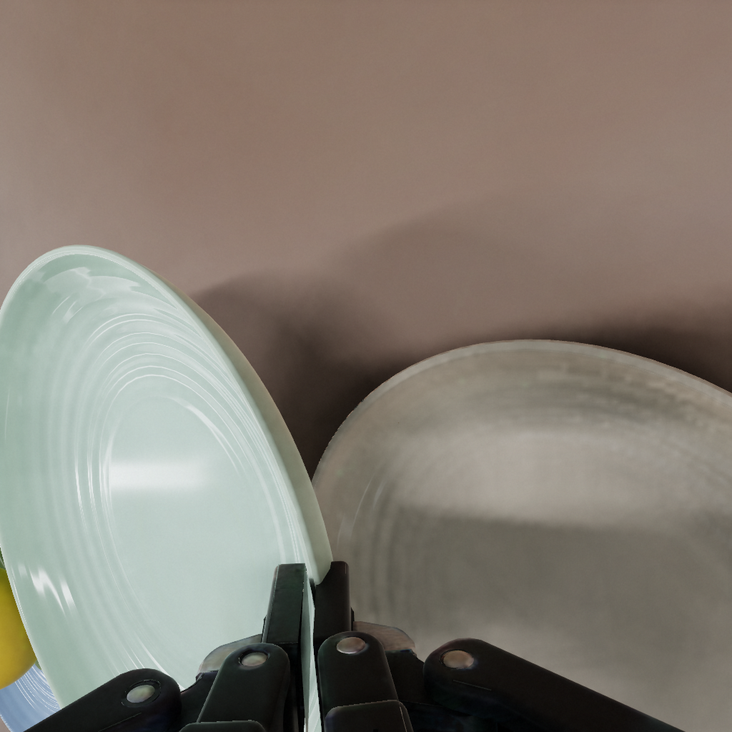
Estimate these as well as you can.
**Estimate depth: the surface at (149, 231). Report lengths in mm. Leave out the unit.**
327

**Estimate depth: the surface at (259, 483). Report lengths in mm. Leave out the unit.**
195

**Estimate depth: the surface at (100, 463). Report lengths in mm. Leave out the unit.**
261

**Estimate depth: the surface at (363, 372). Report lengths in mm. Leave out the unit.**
250

